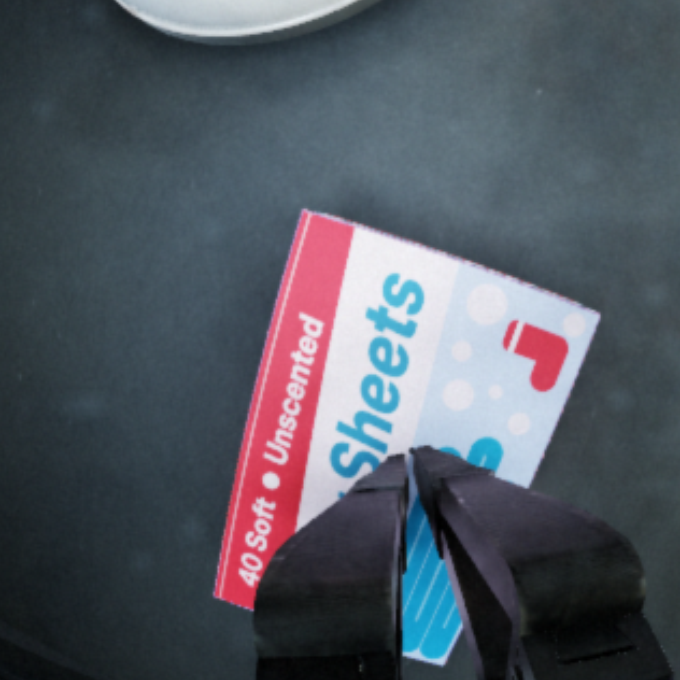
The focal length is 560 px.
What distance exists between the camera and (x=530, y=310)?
132 mm

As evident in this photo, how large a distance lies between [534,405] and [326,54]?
12.1 cm

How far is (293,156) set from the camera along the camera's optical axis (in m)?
0.168

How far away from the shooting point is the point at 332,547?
8.7 cm

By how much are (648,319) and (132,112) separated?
18.2 cm

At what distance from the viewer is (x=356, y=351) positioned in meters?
0.141

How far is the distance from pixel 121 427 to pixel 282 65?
0.134 m

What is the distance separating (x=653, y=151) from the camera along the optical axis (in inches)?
5.90

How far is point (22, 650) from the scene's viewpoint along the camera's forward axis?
236mm

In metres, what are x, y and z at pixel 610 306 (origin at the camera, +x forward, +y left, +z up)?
(0.161, -0.083, 0.012)

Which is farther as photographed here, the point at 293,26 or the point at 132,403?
the point at 132,403

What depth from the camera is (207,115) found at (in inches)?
6.69

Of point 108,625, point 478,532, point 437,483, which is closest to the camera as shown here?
point 478,532

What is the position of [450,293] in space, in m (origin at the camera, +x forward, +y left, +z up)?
(0.135, -0.027, 0.011)

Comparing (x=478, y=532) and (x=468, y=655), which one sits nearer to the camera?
(x=478, y=532)

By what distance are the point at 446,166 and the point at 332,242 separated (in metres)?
0.050

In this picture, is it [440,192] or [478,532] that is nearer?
[478,532]

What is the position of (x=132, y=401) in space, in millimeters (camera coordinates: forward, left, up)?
(193, 75, -20)

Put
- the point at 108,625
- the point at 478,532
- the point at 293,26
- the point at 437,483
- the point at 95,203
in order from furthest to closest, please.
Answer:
the point at 108,625 > the point at 95,203 > the point at 293,26 > the point at 437,483 > the point at 478,532

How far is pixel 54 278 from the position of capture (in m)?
0.189

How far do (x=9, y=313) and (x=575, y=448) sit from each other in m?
0.212

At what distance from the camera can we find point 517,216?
161mm

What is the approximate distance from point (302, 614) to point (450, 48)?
156 millimetres
